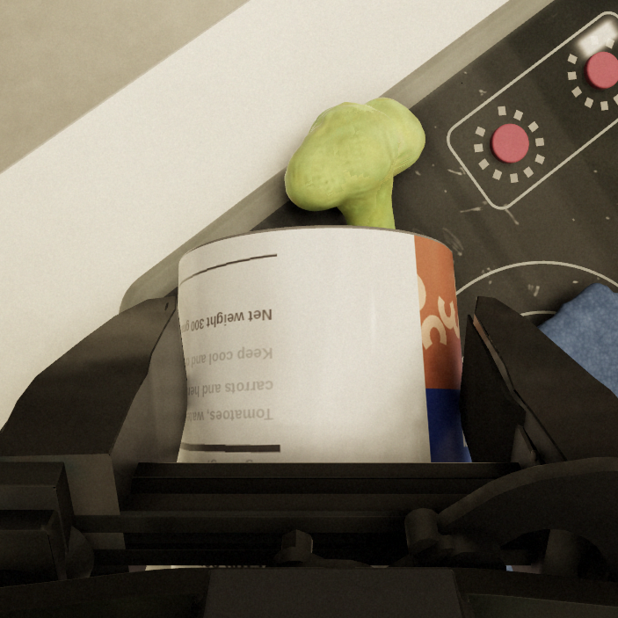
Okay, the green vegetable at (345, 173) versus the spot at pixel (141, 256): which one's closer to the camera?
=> Closer: the green vegetable at (345, 173)
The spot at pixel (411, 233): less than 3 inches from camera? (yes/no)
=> no
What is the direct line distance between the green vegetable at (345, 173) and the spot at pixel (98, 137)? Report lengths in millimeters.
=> Around 71 millimeters, point to point.
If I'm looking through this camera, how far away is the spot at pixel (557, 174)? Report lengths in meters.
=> I'd estimate 0.196 meters.
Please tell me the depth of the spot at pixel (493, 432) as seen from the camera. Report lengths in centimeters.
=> It's roughly 10.2 centimeters from the lens.
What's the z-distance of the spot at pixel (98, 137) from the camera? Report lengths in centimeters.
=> About 18.0 centimeters.
